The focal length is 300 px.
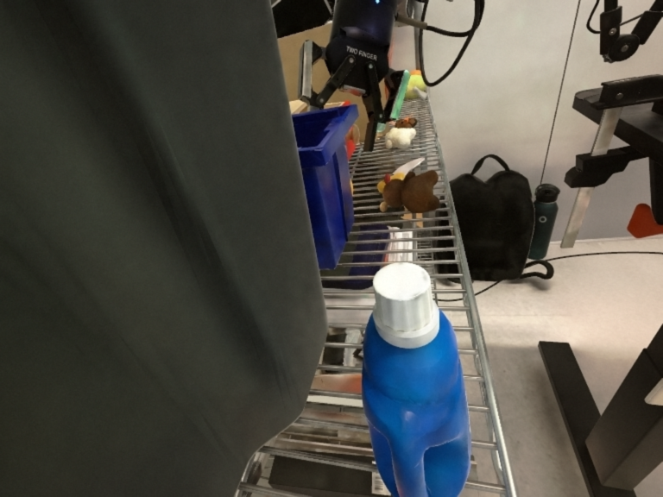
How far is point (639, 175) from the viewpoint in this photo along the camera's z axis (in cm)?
108.9

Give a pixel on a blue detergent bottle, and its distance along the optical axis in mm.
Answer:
[426,407], 107 mm

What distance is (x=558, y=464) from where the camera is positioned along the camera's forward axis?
0.71 m

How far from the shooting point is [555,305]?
3.479ft

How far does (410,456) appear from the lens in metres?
0.10

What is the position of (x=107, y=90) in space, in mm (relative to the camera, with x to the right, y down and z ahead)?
(-50, -36, 67)

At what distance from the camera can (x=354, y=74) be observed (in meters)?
0.36

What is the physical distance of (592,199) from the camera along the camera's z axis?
1.17 m

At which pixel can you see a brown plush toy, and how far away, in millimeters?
[420, 191], 345 millimeters

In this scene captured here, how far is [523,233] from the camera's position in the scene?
1096 mm

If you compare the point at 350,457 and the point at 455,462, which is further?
the point at 350,457

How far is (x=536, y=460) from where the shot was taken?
2.396ft

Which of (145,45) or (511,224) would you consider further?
(511,224)

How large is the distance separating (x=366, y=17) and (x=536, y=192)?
1080 mm

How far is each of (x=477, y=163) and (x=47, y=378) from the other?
1247 millimetres

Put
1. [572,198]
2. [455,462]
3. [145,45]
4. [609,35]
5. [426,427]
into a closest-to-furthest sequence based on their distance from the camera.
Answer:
[145,45] → [426,427] → [455,462] → [609,35] → [572,198]

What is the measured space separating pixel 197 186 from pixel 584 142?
138.7 cm

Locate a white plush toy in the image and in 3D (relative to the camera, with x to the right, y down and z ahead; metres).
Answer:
[405, 137], at (0.134, -0.202, 0.543)

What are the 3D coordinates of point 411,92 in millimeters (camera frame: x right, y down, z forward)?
(225, -439, 842)

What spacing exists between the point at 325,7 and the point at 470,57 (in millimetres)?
626
